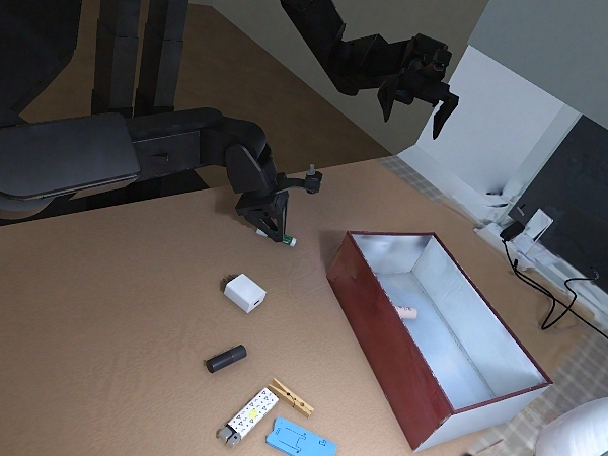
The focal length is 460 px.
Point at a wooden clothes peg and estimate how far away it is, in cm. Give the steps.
Pixel: (283, 390)
Edge pixels: (275, 387), (311, 414)
Size in pixels = √((311 - 275)² + (414 - 387)²) = 45 px
Physical size ≈ 5.5 cm
Depth = focal length · physical size / size in pixels = 460 · 5.5 / 45 = 56.2 cm
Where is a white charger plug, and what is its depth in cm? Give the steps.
Pixel: (247, 294)
Edge pixels: (230, 281), (259, 304)
Size in pixels = √((259 - 230)² + (304 - 281)²) = 37 px
Physical size ≈ 5.4 cm
Depth = focal length · physical size / size in pixels = 460 · 5.4 / 37 = 67.1 cm
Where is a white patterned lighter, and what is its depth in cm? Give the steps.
Pixel: (240, 421)
Edge pixels: (224, 441), (272, 393)
Size in pixels = √((272 - 224)² + (441 - 393)²) = 68 px
Physical size ≈ 8.2 cm
Depth = focal length · physical size / size in pixels = 460 · 8.2 / 68 = 55.5 cm
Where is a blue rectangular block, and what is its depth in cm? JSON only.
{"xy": [301, 448], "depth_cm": 54.2}
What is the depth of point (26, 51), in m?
0.540
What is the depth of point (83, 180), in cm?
54.7
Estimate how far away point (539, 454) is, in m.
0.639
